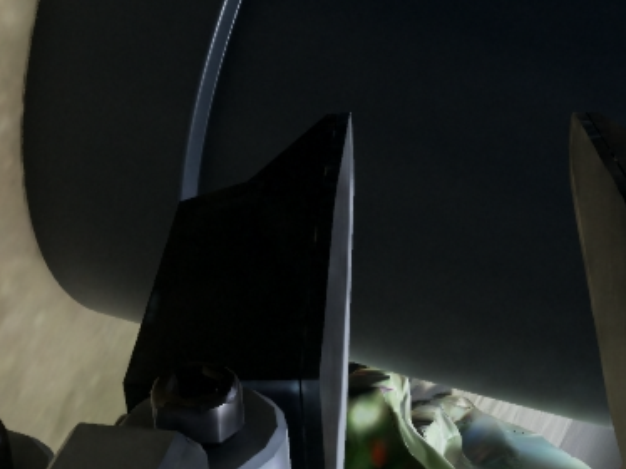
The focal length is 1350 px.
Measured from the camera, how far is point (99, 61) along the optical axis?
0.317 meters

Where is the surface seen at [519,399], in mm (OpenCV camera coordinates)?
(55, 44, 357)

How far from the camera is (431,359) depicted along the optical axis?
350mm

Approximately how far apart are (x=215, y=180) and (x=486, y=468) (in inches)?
23.96

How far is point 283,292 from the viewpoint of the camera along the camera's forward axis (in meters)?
0.094

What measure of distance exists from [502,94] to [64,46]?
0.102 meters

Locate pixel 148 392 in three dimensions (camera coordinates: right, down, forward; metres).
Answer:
(-0.010, 0.010, 0.085)

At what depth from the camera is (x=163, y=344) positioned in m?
0.089

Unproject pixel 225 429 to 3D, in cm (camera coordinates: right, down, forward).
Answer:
(-0.5, 1.1, 7.6)

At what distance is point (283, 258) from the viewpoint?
0.098m

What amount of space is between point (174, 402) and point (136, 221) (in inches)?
10.44

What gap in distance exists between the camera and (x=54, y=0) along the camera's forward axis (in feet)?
1.035

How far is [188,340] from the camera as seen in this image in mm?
89

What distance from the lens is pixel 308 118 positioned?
0.313 metres

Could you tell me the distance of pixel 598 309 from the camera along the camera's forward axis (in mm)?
120

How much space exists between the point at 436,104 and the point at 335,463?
0.213 meters
